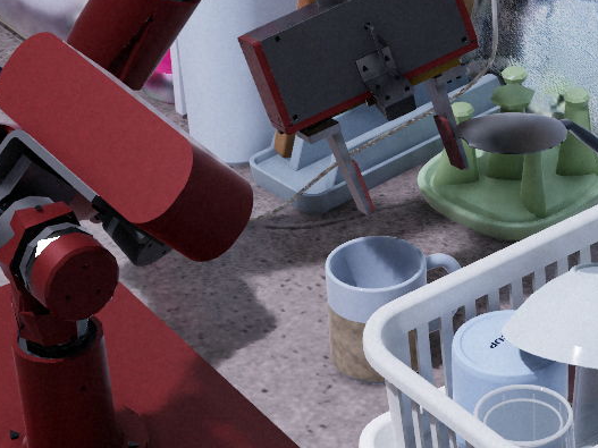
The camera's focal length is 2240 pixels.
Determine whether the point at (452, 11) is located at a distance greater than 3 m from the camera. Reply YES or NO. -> NO
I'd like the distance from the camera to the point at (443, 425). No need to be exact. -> Around 1.6 m.
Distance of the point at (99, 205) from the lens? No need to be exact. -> It's about 1.0 m away.
